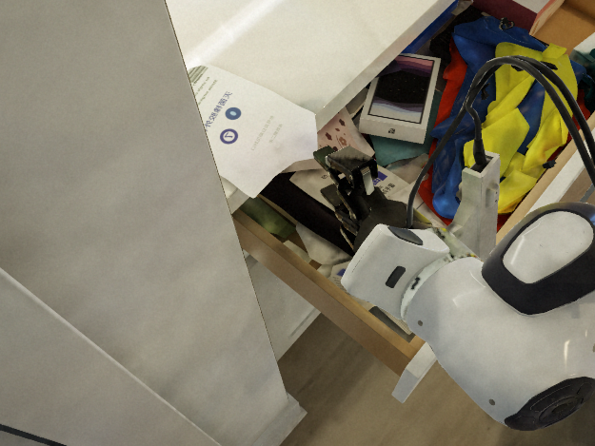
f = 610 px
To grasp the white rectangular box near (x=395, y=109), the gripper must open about 97 millimeters.
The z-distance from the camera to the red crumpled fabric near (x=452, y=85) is 931 millimeters.
